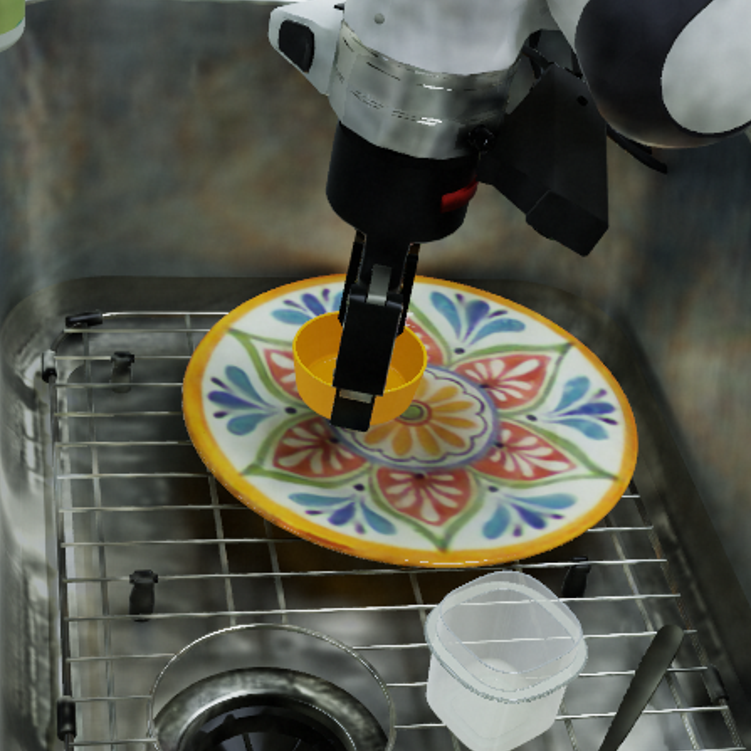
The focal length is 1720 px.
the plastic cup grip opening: 3.2 inches
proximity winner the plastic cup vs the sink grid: The plastic cup
